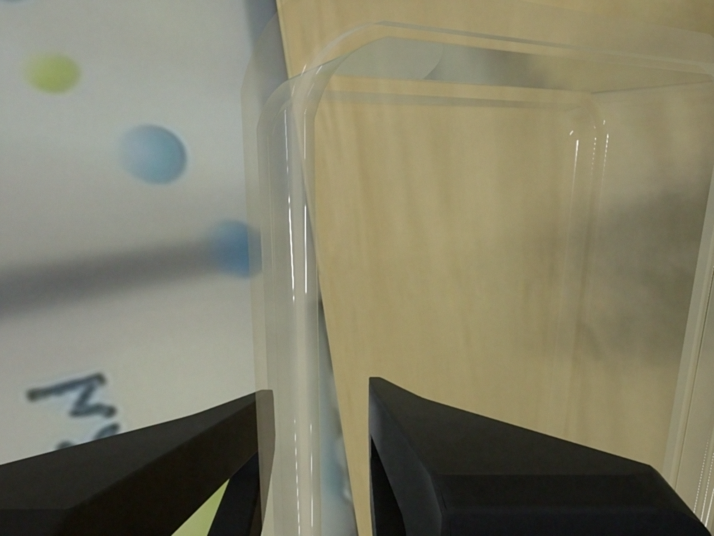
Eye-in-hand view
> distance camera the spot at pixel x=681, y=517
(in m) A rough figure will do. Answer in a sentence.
The spot at pixel x=681, y=517 lies at roughly 0.04 meters from the camera.
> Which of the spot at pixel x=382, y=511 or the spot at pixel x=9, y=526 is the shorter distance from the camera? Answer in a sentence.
Between the spot at pixel x=9, y=526 and the spot at pixel x=382, y=511, the nearer to the camera turns out to be the spot at pixel x=9, y=526.
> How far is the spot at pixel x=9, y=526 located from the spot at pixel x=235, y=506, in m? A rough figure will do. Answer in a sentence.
The 3D distance between the spot at pixel x=9, y=526 and the spot at pixel x=235, y=506 comes to 0.06 meters.
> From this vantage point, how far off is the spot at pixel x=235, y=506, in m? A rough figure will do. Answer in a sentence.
Seen from the camera, the spot at pixel x=235, y=506 lies at a depth of 0.09 meters.
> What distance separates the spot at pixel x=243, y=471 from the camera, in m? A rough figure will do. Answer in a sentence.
The camera is separated from the spot at pixel x=243, y=471 by 0.10 meters.
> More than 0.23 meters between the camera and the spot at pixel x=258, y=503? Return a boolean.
False
